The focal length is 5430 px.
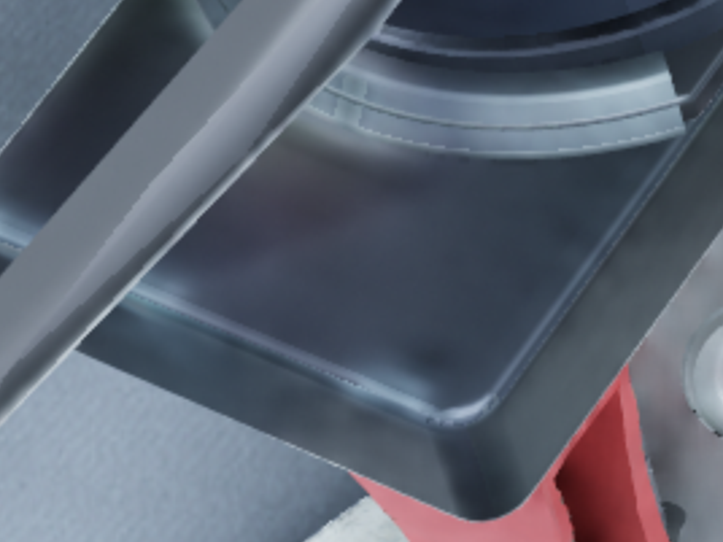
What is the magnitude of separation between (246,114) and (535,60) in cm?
10.8

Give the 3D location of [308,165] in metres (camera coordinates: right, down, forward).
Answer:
(-0.004, -0.008, 0.418)

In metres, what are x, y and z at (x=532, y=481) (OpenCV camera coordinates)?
(0.013, 0.016, 0.409)

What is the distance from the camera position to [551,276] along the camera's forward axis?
40.5 cm

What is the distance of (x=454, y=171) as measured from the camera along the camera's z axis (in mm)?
414

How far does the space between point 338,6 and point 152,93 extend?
0.124 meters

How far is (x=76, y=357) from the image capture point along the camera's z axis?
0.525m

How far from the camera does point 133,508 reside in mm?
517

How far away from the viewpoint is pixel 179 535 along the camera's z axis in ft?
1.689

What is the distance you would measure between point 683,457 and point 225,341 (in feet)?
0.256

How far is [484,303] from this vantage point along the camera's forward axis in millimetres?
405

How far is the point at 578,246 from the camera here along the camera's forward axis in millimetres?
406

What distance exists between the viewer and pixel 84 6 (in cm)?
54.6

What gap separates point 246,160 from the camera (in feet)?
1.010

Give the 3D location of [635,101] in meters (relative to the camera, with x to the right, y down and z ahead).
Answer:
(0.021, -0.013, 0.410)

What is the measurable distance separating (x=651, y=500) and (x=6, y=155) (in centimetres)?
6.8
